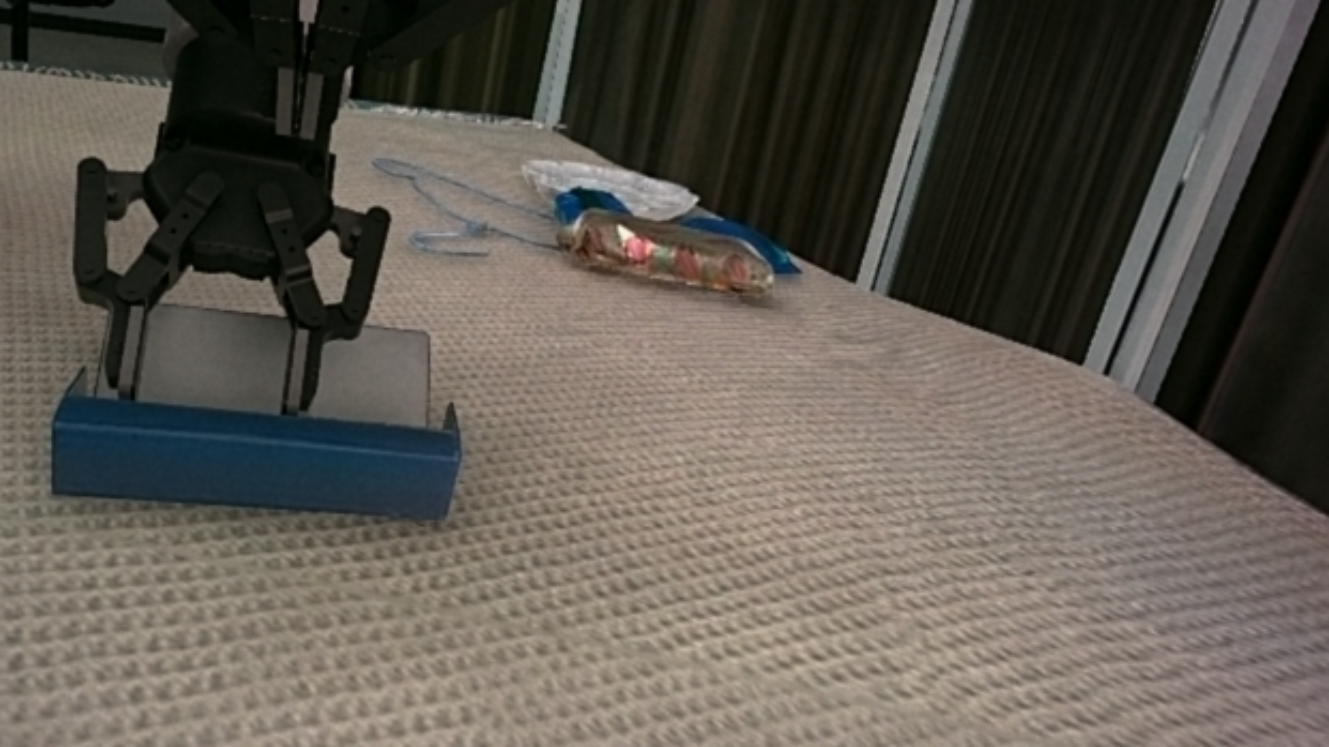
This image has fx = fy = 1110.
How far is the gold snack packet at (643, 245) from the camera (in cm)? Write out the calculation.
True span ≈ 17.0 cm
Opposite edges: (561, 229), (772, 272)
Span in pixels = sqrt((772 - 561)^2 + (272 - 229)^2) = 215 px
Distance from the camera = focal length * true span / span in pixels = 1110 * 17.0 / 215 = 87.8 cm
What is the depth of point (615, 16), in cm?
162.6
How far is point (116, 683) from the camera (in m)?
0.34
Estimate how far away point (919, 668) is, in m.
0.43
